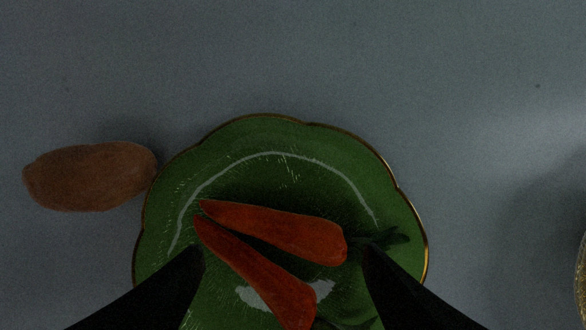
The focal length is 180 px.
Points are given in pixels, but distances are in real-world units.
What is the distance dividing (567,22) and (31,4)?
54.3cm

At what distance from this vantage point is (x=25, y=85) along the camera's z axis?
20.5cm

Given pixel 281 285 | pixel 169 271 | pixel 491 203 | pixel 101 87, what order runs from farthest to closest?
pixel 101 87, pixel 491 203, pixel 281 285, pixel 169 271

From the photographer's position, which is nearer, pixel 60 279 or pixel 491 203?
pixel 491 203

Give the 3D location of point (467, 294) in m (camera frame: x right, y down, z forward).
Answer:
(0.174, 0.129, 0.184)

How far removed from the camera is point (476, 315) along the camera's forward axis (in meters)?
0.184

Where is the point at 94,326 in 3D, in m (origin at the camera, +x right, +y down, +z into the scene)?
(-0.066, 0.054, 0.061)

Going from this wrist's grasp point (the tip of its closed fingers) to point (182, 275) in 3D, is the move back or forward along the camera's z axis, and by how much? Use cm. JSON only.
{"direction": "back", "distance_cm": 2.3}

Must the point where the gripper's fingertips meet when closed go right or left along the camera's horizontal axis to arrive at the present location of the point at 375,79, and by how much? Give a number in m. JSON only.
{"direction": "right", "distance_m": 0.086}

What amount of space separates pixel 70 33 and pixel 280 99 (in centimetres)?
24.2

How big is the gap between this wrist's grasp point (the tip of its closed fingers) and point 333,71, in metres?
0.171

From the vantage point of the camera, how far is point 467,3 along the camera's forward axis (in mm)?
175

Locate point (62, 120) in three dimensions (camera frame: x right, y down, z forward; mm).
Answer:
(-255, -50, 203)

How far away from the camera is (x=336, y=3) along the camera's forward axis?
18.2 centimetres

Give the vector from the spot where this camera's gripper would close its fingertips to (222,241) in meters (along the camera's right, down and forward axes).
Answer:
(-0.060, 0.014, 0.053)

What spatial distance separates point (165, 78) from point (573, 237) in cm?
43.4

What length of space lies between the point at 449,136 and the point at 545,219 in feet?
0.397

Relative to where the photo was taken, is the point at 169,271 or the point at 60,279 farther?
the point at 60,279

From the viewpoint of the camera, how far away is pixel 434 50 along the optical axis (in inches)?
7.00

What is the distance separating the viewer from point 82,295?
20.9 centimetres

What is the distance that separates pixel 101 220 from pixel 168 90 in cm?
16.3

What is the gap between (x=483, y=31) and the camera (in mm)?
175

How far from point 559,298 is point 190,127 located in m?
0.404

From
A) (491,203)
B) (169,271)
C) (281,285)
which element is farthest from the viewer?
(491,203)

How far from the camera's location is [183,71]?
193 millimetres

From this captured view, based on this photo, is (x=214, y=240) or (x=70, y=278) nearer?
(x=214, y=240)

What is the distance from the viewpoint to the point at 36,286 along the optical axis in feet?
0.696
